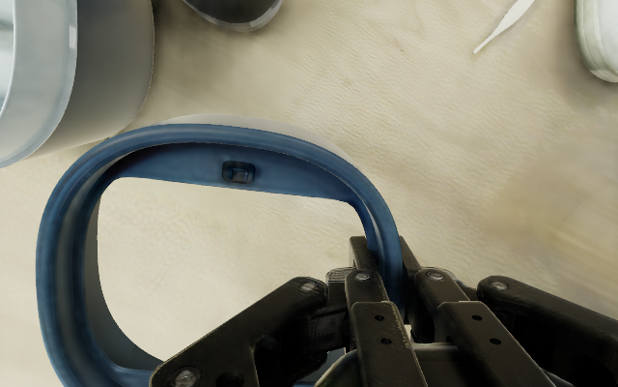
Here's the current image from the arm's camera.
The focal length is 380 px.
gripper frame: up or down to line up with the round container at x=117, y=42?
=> up
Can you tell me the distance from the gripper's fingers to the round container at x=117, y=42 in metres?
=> roughly 0.159 m
